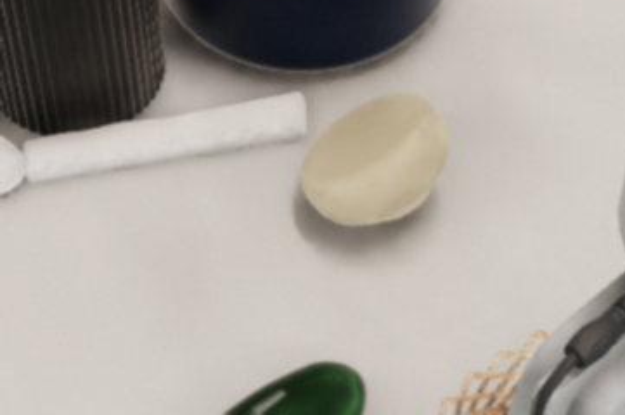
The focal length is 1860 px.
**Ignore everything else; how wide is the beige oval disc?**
I'd say 0.077 m.

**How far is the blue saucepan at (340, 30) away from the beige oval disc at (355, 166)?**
My estimate is 0.099 m.

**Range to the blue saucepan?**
Roughly 0.984 m.

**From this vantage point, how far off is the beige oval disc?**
Somewhere near 0.914 m.

